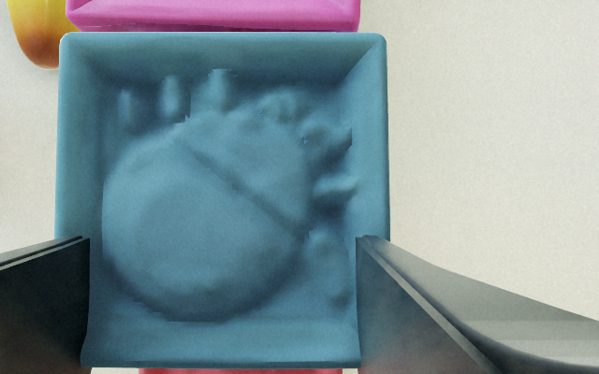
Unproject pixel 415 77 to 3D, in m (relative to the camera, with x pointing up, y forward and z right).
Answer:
(0.040, 0.220, 0.042)

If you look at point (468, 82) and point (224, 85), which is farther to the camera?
point (468, 82)

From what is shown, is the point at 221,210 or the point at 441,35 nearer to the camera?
the point at 221,210

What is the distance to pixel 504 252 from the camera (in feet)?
0.703

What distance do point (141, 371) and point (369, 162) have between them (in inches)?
3.77

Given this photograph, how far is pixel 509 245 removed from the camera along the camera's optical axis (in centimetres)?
21.4

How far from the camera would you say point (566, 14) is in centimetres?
22.2

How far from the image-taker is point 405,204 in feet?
0.708

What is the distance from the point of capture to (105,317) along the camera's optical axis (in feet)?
0.323

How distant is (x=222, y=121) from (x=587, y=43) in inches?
6.88

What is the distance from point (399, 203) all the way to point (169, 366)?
0.443 feet

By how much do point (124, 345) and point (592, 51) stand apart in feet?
0.654

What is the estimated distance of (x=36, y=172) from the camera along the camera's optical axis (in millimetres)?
217

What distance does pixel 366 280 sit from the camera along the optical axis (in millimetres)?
85

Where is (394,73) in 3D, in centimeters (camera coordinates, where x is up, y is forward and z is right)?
(4.2, 22.0, 3.5)

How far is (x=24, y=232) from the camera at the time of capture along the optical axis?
215 millimetres

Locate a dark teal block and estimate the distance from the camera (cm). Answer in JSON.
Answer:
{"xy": [185, 138], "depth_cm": 10.0}
